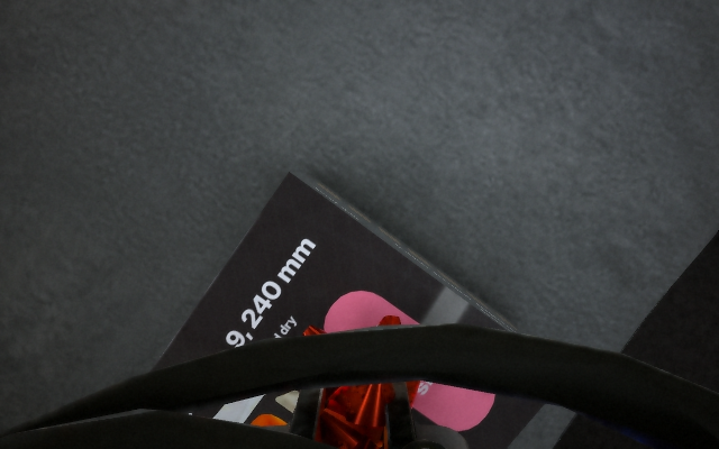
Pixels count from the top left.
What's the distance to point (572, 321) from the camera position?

~20.9 centimetres

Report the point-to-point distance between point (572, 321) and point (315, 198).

~15.2 centimetres

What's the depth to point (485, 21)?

~18.6 centimetres

